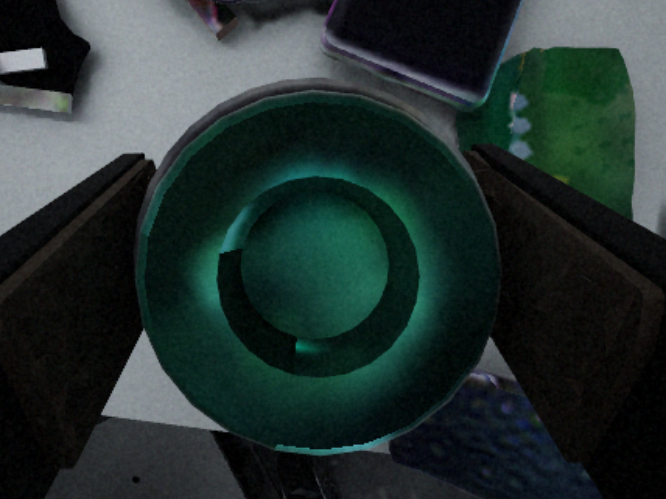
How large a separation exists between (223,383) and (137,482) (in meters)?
0.798

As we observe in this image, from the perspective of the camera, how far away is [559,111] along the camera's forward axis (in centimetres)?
18.0

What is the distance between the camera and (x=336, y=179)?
0.151 feet

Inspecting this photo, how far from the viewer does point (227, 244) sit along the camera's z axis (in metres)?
0.047

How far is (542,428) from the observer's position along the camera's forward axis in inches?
7.39

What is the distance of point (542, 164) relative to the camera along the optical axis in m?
0.182

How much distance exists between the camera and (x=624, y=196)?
0.612 feet

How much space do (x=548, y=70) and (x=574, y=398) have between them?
0.173 metres

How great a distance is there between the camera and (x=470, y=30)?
18.1 centimetres

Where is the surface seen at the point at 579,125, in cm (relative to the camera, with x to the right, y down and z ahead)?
(10.4, -5.4, 18.1)

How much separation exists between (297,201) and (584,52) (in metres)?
0.184

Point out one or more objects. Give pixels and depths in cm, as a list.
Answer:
- dark green-topped cylinder [302, 316]: 5.6 cm

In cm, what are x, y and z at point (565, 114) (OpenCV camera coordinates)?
(9.8, -5.8, 18.0)

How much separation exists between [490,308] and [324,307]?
0.068 ft

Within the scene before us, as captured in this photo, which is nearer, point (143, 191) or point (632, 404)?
point (632, 404)

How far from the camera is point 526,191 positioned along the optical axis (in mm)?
60
